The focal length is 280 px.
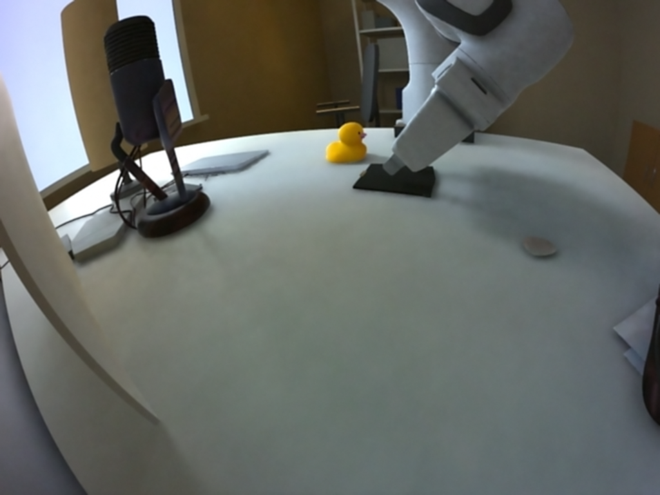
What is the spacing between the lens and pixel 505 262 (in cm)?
19.9

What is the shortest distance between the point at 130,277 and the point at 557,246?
42.3 centimetres

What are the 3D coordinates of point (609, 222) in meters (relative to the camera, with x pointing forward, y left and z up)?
(0.220, -0.331, 0.029)

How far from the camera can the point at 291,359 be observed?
15.5cm

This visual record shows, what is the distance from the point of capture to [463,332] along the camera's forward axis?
15.4cm

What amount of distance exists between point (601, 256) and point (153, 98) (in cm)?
50.1

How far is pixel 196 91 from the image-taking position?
1376 mm

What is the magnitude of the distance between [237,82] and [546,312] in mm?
2080

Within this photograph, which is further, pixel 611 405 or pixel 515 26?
pixel 515 26

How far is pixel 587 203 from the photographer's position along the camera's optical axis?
260 mm

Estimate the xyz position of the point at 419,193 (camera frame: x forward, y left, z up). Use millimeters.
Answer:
(310, -103, 62)

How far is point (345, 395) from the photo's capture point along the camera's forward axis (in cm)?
13.2

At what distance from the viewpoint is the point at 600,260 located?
17.6 centimetres

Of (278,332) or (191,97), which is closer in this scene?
(278,332)

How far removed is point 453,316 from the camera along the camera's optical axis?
16.5 centimetres

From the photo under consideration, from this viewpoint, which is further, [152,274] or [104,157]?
[104,157]

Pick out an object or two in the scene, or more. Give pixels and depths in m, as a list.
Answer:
- microphone (137, 111): 0.254 m
- yellow rubber duck (352, 133): 0.428 m

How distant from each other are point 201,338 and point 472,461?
176mm
